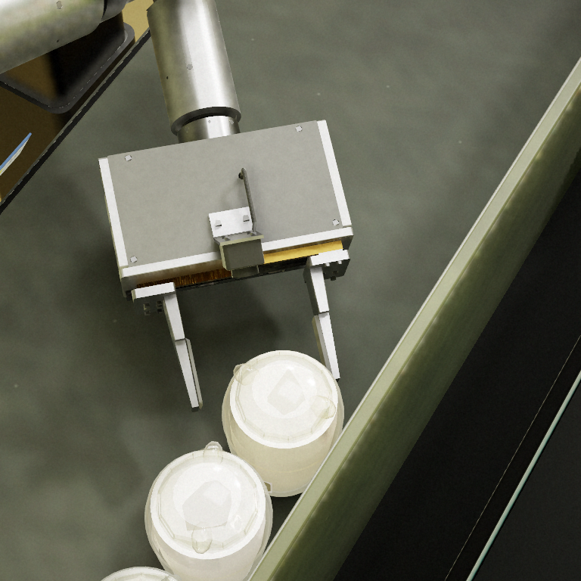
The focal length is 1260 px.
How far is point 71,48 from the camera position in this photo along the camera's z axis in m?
1.42

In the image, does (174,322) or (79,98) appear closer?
(174,322)

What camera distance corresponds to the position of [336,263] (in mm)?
805

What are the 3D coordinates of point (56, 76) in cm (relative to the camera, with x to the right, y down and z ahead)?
(-26.6, -24.3, 142.8)

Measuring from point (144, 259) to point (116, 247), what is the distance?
0.065ft

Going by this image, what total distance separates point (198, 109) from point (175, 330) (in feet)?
0.48

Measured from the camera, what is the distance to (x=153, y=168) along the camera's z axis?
80.7cm

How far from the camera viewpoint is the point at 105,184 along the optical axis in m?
0.80

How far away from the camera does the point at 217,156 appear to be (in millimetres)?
813

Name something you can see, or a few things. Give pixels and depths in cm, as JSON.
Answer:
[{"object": "translucent white tub", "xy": [232, 569], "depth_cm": 70.7}]

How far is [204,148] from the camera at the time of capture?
0.81 metres

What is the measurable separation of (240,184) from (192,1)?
13.5 cm

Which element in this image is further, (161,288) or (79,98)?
(79,98)

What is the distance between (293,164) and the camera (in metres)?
0.82

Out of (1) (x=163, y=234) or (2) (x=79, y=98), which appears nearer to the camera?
(1) (x=163, y=234)

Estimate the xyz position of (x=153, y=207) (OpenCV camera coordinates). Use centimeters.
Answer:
(-8.7, -5.3, 79.9)

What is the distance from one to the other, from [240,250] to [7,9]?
19.5 centimetres

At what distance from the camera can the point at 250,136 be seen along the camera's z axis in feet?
2.69
